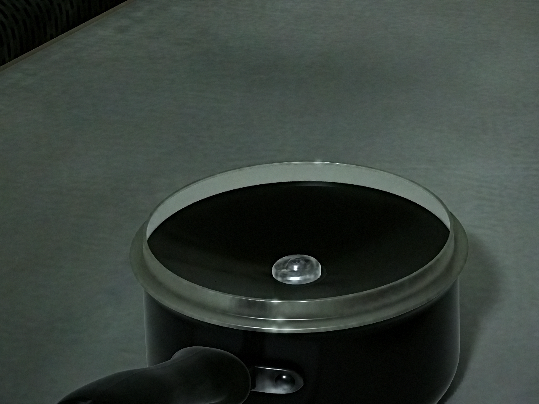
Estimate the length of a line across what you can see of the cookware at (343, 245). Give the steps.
Physical span ≈ 15.1 cm
Edges: (129, 252), (468, 241)
Span in pixels = sqrt((468 - 129)^2 + (252 - 241)^2) = 339 px
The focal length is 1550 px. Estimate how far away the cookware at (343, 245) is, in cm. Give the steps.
Depth = focal length * physical span / span in pixels = 1550 * 15.1 / 339 = 69.0 cm
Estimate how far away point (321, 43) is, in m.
1.136
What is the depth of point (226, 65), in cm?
110.2
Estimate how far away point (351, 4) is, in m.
1.212
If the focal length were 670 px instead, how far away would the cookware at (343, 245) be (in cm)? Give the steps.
Depth = focal length * physical span / span in pixels = 670 * 15.1 / 339 = 29.8 cm
